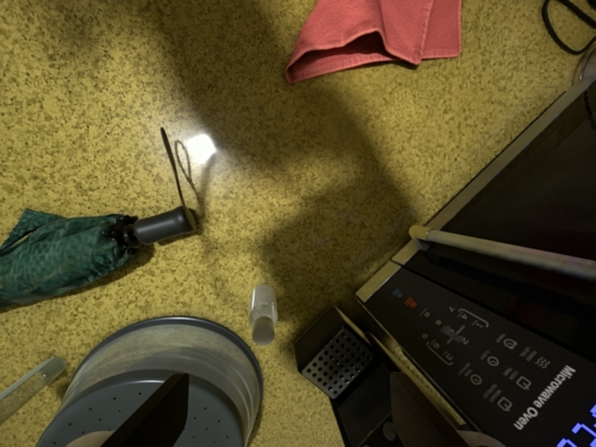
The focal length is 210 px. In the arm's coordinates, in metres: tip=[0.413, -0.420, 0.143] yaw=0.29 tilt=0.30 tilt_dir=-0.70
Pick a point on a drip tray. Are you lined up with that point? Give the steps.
Drip tray: pixel (337, 341)
Where the gripper would land: (271, 256)
Gap right in the picture ≈ 0.085 m
Gap up in the picture ≈ -0.107 m
Picture right, in the arm's axes = (cos(yaw), sin(yaw)) = (cos(0.29), sin(0.29)) = (0.958, 0.286)
Picture up, in the arm's axes = (-sin(yaw), cos(yaw)) = (-0.286, 0.958)
Move = gap right × picture right + gap up × picture up = 0.085 × (0.958, 0.286) + (-0.107) × (-0.286, 0.958) = (0.112, -0.078) m
Goal = tip + move = (0.413, -0.420) + (0.112, -0.078) = (0.525, -0.498) m
Distance to move = √(0.112² + (-0.078)²) = 0.136 m
Lined up (within 0.02 m)? 0.136 ≥ 0.02, so no
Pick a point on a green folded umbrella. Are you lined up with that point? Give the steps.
Green folded umbrella: pixel (88, 239)
Where the gripper would land: (271, 256)
Gap right in the picture ≈ -0.192 m
Gap up in the picture ≈ 0.044 m
Picture right, in the arm's axes = (cos(yaw), sin(yaw)) = (cos(0.29), sin(0.29)) = (0.958, 0.286)
Picture up, in the arm's axes = (-sin(yaw), cos(yaw)) = (-0.286, 0.958)
Move = gap right × picture right + gap up × picture up = -0.192 × (0.958, 0.286) + 0.044 × (-0.286, 0.958) = (-0.197, -0.013) m
Goal = tip + move = (0.413, -0.420) + (-0.197, -0.013) = (0.216, -0.433) m
Distance to move = √((-0.197)² + (-0.013)²) = 0.197 m
Lined up (within 0.02 m)? 0.197 ≥ 0.02, so no
